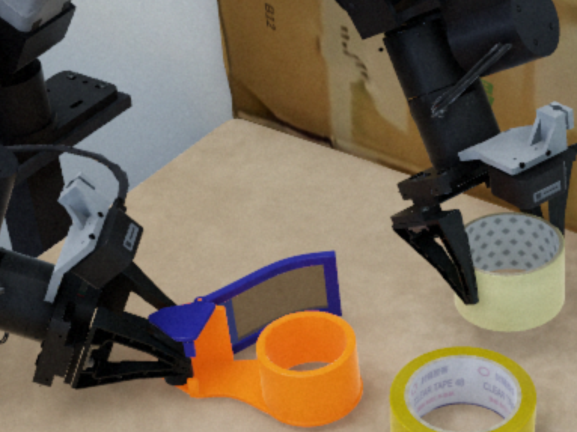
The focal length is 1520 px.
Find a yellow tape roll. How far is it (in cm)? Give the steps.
Location: (415, 396)
Opposite edges: (390, 419), (534, 419)
Size in pixels = 534 - 390 = 144 px
Physical size: about 10.0 cm
Distance from the camera = focal length * physical size / size in pixels = 1520 * 10.0 / 144 = 105.6 cm
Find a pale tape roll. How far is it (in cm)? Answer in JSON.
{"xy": [541, 280], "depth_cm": 112.0}
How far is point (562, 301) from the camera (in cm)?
116.0
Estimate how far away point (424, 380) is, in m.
1.09
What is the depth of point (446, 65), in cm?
109.1
